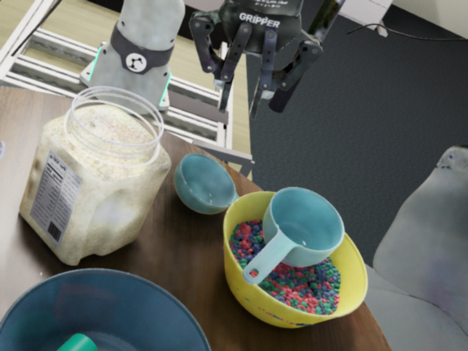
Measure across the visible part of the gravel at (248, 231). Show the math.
Physical size: about 3.0 cm
Endpoints: (243, 221), (255, 244)
Apparent size = sqrt((255 - 243)^2 + (244 - 221)^2) = 26 px
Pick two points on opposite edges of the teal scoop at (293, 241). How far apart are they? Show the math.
Physical size: about 7.7 cm
Endpoints: (262, 230), (328, 255)
Apparent size = sqrt((328 - 262)^2 + (255 - 230)^2) = 71 px
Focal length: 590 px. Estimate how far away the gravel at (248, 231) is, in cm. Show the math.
Distance from the camera = focal length * physical size / apparent size = 590 * 3.0 / 26 = 68.1 cm
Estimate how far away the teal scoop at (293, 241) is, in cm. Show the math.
Distance from the camera = focal length * physical size / apparent size = 590 * 7.7 / 71 = 64.0 cm
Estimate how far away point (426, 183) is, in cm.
197.2
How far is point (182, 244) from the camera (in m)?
0.675
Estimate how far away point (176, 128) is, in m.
1.248
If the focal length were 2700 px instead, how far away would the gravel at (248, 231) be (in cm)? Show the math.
Distance from the camera = focal length * physical size / apparent size = 2700 * 3.0 / 26 = 311.5 cm
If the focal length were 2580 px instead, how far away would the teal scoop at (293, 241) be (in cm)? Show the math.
Distance from the camera = focal length * physical size / apparent size = 2580 * 7.7 / 71 = 279.8 cm
